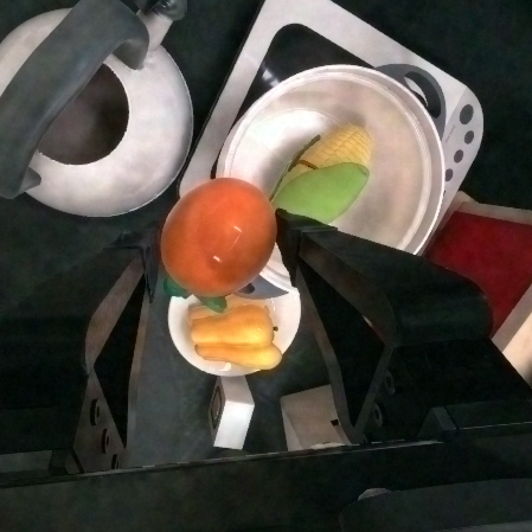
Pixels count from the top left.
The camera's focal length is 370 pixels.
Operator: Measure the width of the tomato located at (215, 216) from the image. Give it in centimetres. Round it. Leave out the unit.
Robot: 4
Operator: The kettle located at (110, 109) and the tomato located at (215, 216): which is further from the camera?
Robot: kettle
